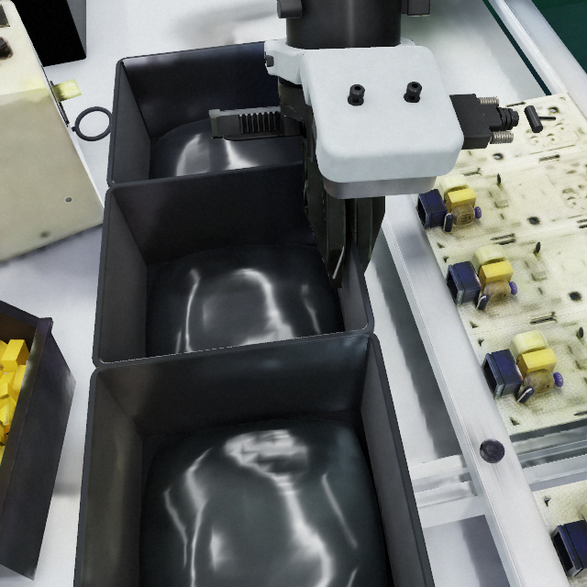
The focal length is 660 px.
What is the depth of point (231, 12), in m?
0.729
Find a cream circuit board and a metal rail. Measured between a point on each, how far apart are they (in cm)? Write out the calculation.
Cream circuit board: at (535, 278), depth ≈ 41.6 cm
Metal rail: at (529, 537), depth ≈ 32.5 cm
Difference across the image ≈ 13.5 cm
Depth difference = 41.6 − 32.5 = 9.1 cm
Total distance = √(difference across the image² + depth difference²) = √(13.5² + 9.1²) = 16.3 cm
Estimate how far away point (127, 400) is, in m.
0.300
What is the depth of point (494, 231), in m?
0.441
